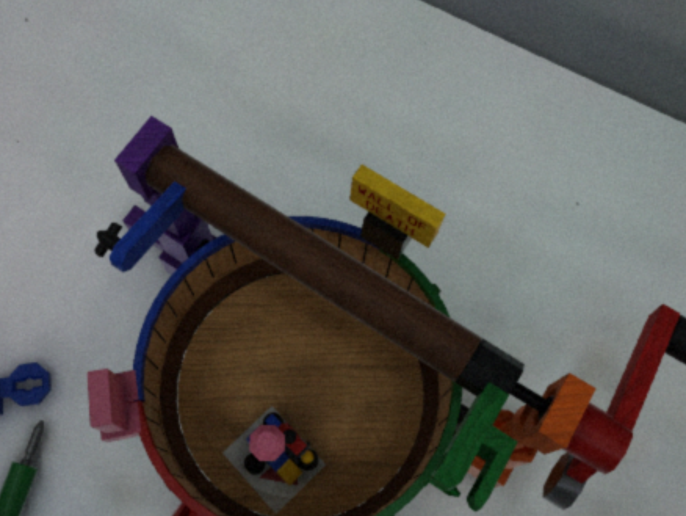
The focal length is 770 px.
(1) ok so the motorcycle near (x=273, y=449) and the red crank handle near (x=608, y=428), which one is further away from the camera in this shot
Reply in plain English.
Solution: The motorcycle.
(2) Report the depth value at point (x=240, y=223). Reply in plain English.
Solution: Estimated at 39.4 centimetres.
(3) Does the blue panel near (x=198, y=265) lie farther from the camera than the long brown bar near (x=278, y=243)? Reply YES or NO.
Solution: YES
